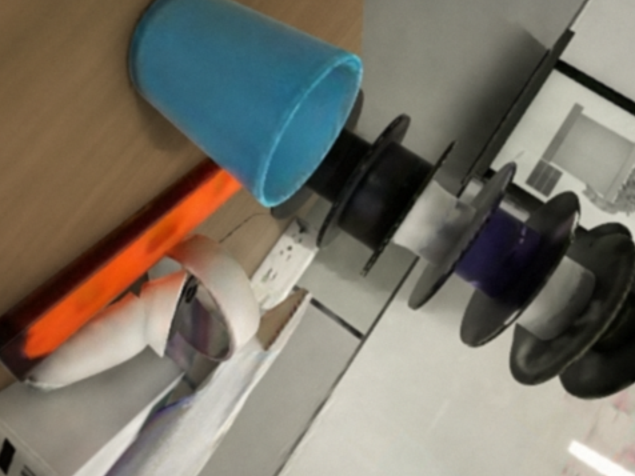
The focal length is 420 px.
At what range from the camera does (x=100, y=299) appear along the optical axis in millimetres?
258

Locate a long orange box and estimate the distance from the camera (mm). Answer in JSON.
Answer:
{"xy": [158, 219], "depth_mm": 260}

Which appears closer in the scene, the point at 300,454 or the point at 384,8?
the point at 300,454

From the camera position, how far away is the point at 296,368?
69.6 centimetres

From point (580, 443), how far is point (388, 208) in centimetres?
49.3

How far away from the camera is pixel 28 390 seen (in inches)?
10.37

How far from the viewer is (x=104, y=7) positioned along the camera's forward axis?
154 mm

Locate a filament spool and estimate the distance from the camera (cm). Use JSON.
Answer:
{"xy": [560, 331], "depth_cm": 44.8}

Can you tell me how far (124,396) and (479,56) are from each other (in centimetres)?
77.5

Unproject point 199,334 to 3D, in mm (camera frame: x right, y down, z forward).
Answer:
(-94, 75, 347)

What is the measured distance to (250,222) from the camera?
0.468 meters

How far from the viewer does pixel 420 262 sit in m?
0.707

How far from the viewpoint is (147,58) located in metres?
0.170

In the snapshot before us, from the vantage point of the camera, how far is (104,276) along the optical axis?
24.5 cm

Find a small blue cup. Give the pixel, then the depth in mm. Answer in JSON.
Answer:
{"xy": [246, 100], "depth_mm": 154}

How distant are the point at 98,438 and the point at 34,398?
45mm

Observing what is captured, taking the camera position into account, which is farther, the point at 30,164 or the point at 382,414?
the point at 382,414

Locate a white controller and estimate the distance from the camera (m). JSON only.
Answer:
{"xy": [174, 300], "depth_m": 0.265}

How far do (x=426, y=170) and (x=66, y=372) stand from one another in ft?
1.246

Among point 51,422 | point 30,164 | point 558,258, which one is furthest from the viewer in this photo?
point 558,258

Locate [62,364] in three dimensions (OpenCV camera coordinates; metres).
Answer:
(-0.149, 0.072, 0.254)
